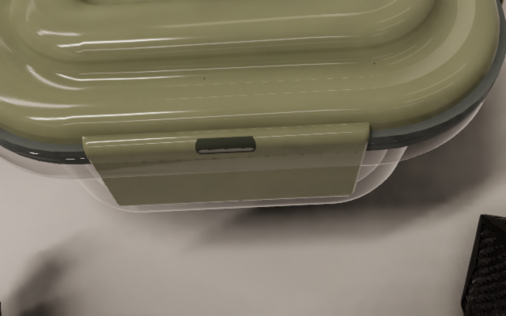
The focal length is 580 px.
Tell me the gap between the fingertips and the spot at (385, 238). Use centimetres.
3.9 cm

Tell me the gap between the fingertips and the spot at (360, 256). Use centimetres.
3.2 cm

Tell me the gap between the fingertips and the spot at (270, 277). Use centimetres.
1.5 cm

